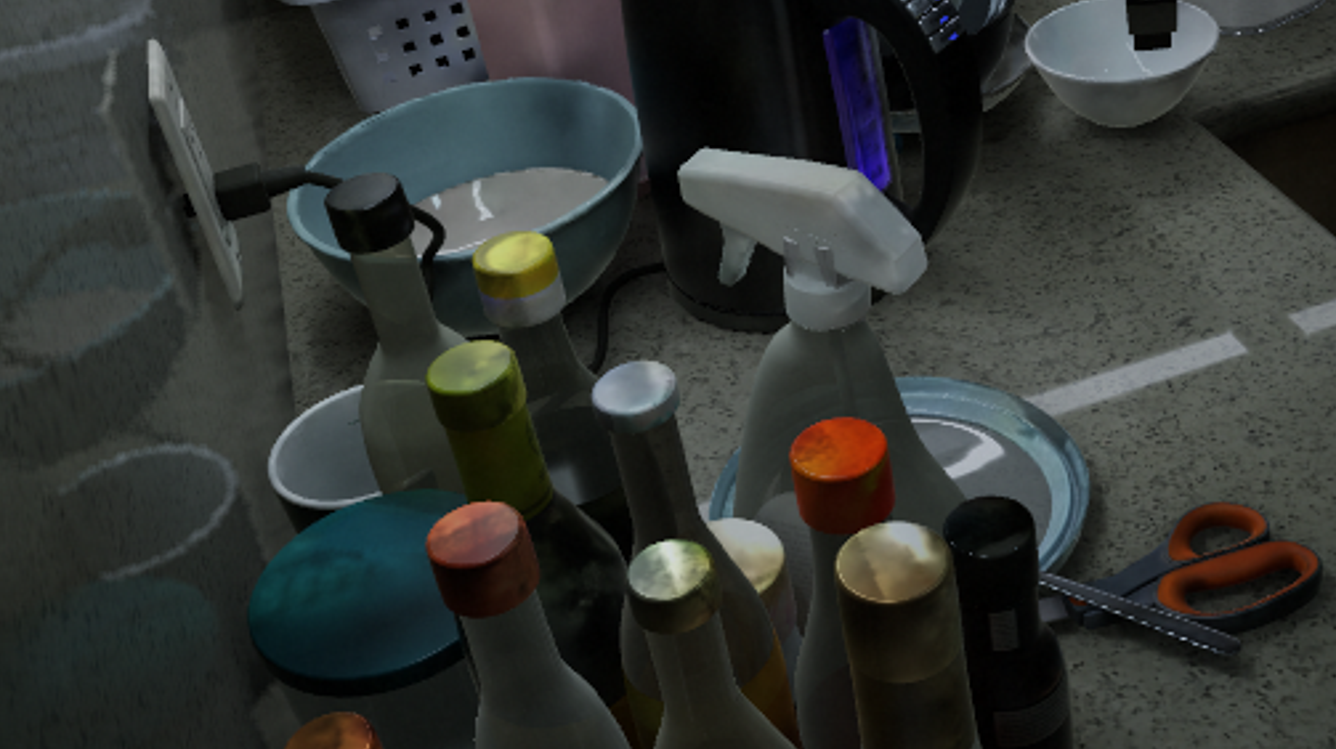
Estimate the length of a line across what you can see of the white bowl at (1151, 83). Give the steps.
True size ~ 11.4 cm
Edges: (1030, 61), (1208, 61)
Apparent size = 1208 - 1030 = 178 px
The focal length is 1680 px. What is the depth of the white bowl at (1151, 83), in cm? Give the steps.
Depth = focal length * true size / apparent size = 1680 * 11.4 / 178 = 107.6 cm
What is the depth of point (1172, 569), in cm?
77.0
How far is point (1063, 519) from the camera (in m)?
0.811
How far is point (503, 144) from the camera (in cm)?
111.3
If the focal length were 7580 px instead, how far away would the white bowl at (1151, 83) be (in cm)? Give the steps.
Depth = focal length * true size / apparent size = 7580 * 11.4 / 178 = 485.5 cm
